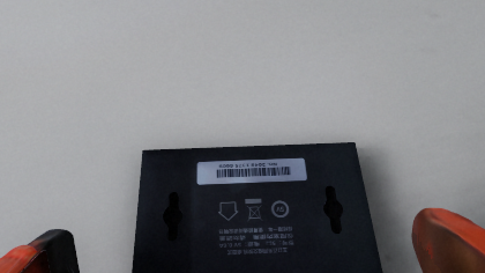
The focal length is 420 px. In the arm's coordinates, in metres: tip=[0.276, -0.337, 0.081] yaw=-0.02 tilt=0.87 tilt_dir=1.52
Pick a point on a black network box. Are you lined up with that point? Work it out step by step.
Black network box: pixel (225, 212)
Going straight down, the gripper lands at: (249, 262)
Gap right in the picture ~ -0.007 m
Gap up in the picture ~ 0.018 m
Picture right, in the arm's axes = (cos(yaw), sin(yaw)) = (cos(-0.02), sin(-0.02)) = (1.000, -0.020)
Picture up, in the arm's axes = (-sin(yaw), cos(yaw)) = (0.020, 1.000)
Move = gap right * picture right + gap up * picture up = -0.007 * (1.000, -0.020) + 0.018 * (0.020, 1.000) = (-0.007, 0.018) m
Target = tip + move = (0.276, -0.337) + (-0.007, 0.018) = (0.269, -0.319) m
Length of the move = sqrt((-0.007)**2 + 0.018**2) = 0.019 m
Lined up (within 0.02 m)? 0.019 < 0.02, so yes
